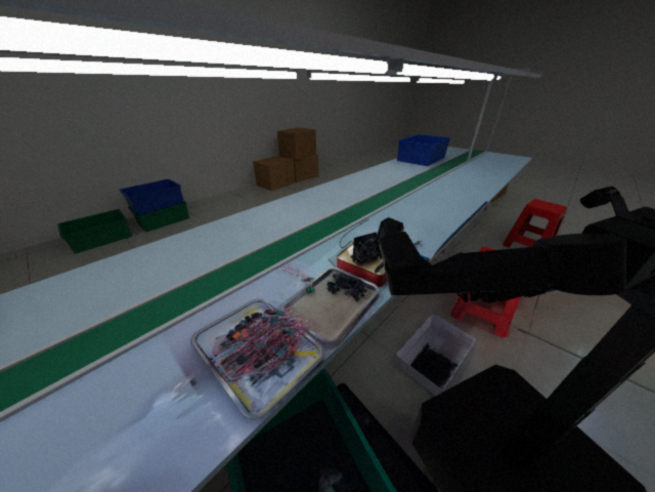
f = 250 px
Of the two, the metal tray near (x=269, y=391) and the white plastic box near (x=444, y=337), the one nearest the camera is the metal tray.
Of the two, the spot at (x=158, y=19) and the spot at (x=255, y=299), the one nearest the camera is the spot at (x=158, y=19).
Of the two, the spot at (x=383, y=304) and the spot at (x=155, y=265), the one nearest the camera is the spot at (x=383, y=304).
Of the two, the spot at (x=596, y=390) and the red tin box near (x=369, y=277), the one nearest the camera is the spot at (x=596, y=390).
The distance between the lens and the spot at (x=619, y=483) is 920 millimetres.
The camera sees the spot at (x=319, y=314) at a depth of 948 millimetres.
